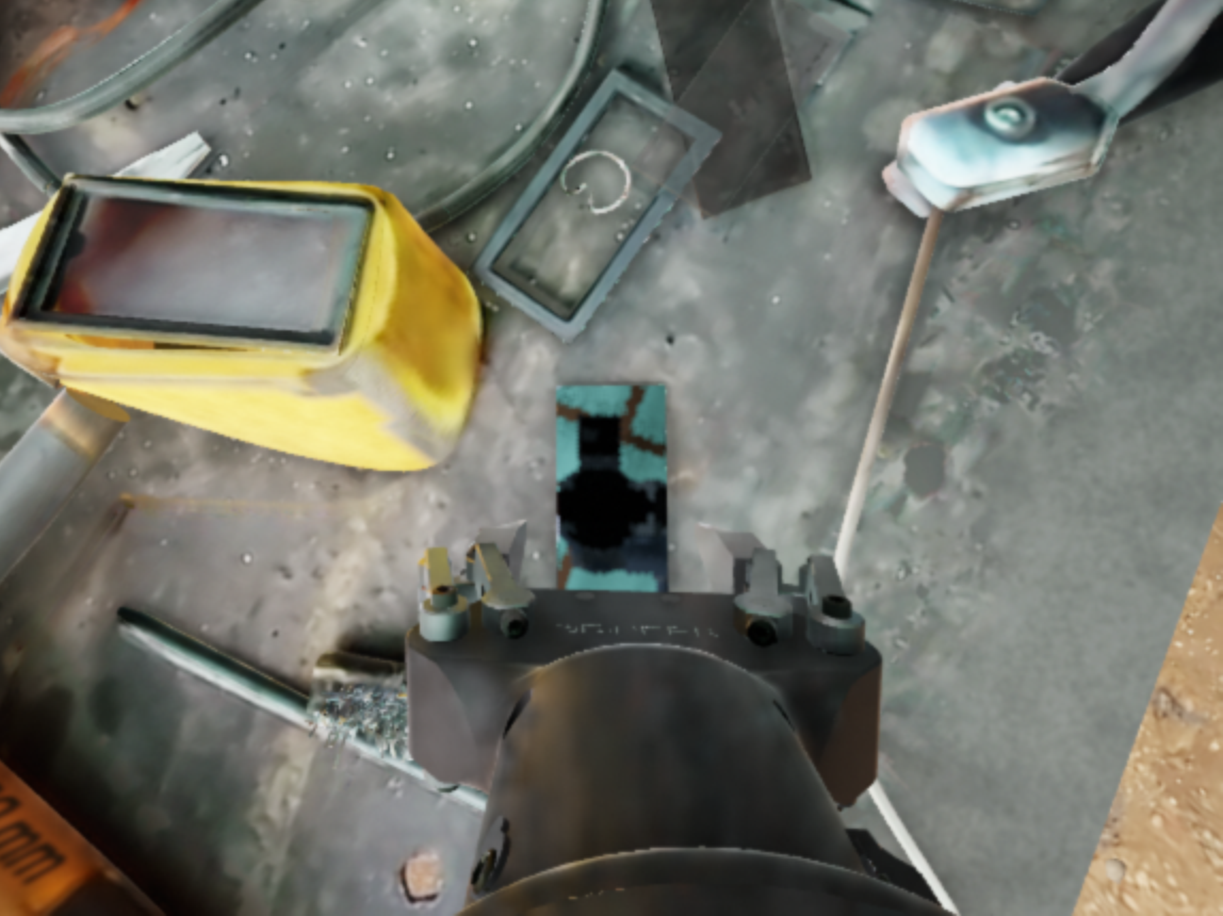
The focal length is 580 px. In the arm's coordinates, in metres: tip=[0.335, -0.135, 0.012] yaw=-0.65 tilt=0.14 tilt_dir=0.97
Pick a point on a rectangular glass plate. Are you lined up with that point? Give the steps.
Rectangular glass plate: at (599, 484)
Where the gripper would land: (606, 513)
Gap right in the image ≈ -0.004 m
Gap up in the image ≈ 0.013 m
Image right, in the arm's axes = (cos(yaw), sin(yaw)) = (cos(-0.65), sin(-0.65)) = (0.796, -0.605)
Image up, in the arm's axes = (-sin(yaw), cos(yaw)) = (0.605, 0.796)
Move = gap right × image right + gap up × image up = -0.004 × (0.796, -0.605) + 0.013 × (0.605, 0.796) = (0.005, 0.013) m
New position = tip + move = (0.335, -0.135) + (0.005, 0.013) = (0.340, -0.122) m
Length of the move = √(0.005² + 0.013²) = 0.014 m
Lined up (within 0.02 m)? 0.014 < 0.02, so yes
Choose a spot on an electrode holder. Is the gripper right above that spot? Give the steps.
Electrode holder: at (1158, 39)
Where the gripper would land: (606, 513)
Gap right in the image ≈ 0.196 m
Gap up in the image ≈ 0.182 m
Image right, in the arm's axes = (cos(yaw), sin(yaw)) = (cos(-0.65), sin(-0.65)) = (0.796, -0.605)
Image up, in the arm's axes = (-sin(yaw), cos(yaw)) = (0.605, 0.796)
Move = gap right × image right + gap up × image up = 0.196 × (0.796, -0.605) + 0.182 × (0.605, 0.796) = (0.266, 0.026) m
New position = tip + move = (0.335, -0.135) + (0.266, 0.026) = (0.601, -0.109) m
Length of the move = √(0.266² + 0.026²) = 0.267 m
Lined up (within 0.02 m)? 0.267 ≥ 0.02, so no
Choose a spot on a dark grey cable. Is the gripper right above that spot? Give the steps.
Dark grey cable: at (124, 90)
Where the gripper would land: (606, 513)
Gap right in the image ≈ -0.214 m
Gap up in the image ≈ 0.187 m
Image right, in the arm's axes = (cos(yaw), sin(yaw)) = (cos(-0.65), sin(-0.65)) = (0.796, -0.605)
Image up, in the arm's axes = (-sin(yaw), cos(yaw)) = (0.605, 0.796)
Move = gap right × image right + gap up × image up = -0.214 × (0.796, -0.605) + 0.187 × (0.605, 0.796) = (-0.057, 0.278) m
New position = tip + move = (0.335, -0.135) + (-0.057, 0.278) = (0.278, 0.143) m
Length of the move = √((-0.057)² + 0.278²) = 0.284 m
Lined up (within 0.02 m)? 0.284 ≥ 0.02, so no
